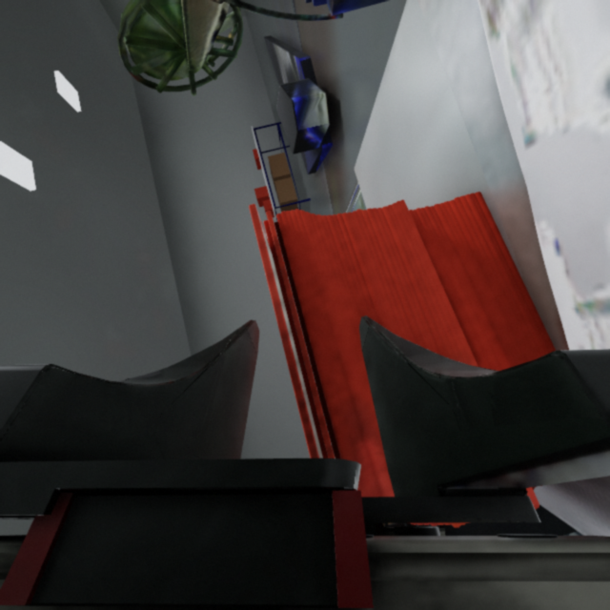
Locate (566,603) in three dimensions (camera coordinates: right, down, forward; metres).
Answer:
(0.023, 0.027, 0.025)

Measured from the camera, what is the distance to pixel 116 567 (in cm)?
2.4

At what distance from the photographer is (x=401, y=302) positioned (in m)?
0.201

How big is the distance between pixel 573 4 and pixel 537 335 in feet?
0.621

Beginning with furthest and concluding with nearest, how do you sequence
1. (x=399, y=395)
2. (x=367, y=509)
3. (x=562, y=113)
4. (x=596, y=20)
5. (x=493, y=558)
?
(x=562, y=113) → (x=596, y=20) → (x=399, y=395) → (x=367, y=509) → (x=493, y=558)

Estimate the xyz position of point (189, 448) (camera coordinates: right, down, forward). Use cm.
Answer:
(-3.1, 3.8, 7.3)

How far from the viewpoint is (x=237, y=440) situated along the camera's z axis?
114 mm

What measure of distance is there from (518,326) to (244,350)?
20.9cm

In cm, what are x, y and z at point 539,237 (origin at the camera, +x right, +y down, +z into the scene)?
(15.3, -4.4, 18.0)

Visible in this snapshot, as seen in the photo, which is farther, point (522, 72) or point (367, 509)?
point (522, 72)

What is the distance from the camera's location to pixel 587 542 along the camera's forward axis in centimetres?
2.7

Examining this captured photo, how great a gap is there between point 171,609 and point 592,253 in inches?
8.57

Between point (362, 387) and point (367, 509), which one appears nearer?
point (367, 509)

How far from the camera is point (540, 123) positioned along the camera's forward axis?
165mm

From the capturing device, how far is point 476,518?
6.3 centimetres

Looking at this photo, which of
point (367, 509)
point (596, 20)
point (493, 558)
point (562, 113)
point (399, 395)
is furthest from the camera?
point (562, 113)

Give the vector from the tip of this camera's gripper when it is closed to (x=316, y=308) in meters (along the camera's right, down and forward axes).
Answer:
(0.007, -0.003, 0.058)

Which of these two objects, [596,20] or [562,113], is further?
[562,113]

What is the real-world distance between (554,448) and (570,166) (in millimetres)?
192

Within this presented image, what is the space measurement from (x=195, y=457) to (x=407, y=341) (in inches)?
3.02

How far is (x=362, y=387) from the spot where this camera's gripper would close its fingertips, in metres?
0.073

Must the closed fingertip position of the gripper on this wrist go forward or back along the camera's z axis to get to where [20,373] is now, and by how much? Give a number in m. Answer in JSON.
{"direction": "back", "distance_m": 0.108}

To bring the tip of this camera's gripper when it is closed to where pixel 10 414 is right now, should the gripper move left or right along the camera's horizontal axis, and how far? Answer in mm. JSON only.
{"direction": "left", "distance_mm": 36}

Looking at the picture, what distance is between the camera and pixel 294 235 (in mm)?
223

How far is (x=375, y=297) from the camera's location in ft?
0.664

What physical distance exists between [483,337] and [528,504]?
0.561ft

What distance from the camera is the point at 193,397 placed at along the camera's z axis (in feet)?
0.249
